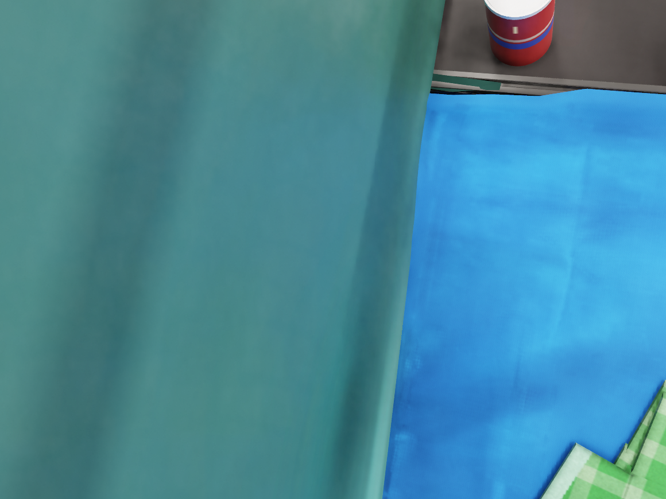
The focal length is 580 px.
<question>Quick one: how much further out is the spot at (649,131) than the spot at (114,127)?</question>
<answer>approximately 12.6 in</answer>
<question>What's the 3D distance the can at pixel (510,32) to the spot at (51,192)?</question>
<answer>approximately 18.5 in</answer>
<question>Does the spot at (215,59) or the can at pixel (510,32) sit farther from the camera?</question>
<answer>the can at pixel (510,32)</answer>
